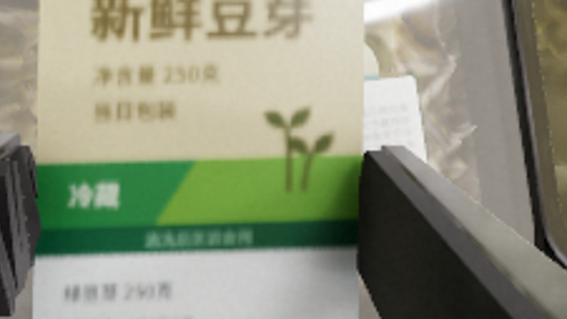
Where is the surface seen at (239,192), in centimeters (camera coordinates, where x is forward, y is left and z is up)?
(8.2, 0.8, -0.6)

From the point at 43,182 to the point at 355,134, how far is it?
0.053 meters

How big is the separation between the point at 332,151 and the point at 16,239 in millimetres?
52

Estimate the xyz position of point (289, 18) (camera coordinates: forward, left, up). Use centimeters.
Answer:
(8.8, 0.0, 2.3)

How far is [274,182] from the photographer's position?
8.3 cm

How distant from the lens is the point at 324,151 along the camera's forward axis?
8.5 cm

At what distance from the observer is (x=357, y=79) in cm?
8.8

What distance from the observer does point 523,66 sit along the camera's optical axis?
16.2cm

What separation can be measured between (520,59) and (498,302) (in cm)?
13.4

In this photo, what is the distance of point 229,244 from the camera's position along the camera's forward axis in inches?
3.17

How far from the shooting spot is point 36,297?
7.4 centimetres

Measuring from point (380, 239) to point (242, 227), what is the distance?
22mm

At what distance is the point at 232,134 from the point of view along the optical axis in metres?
0.083

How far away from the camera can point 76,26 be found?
82 millimetres

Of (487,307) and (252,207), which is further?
(252,207)

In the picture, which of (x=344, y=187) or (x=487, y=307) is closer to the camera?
(x=487, y=307)

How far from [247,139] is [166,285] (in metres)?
0.028

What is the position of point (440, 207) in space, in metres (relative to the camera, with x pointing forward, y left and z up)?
(0.063, -0.019, -0.006)

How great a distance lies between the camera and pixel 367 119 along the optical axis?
14.7 centimetres
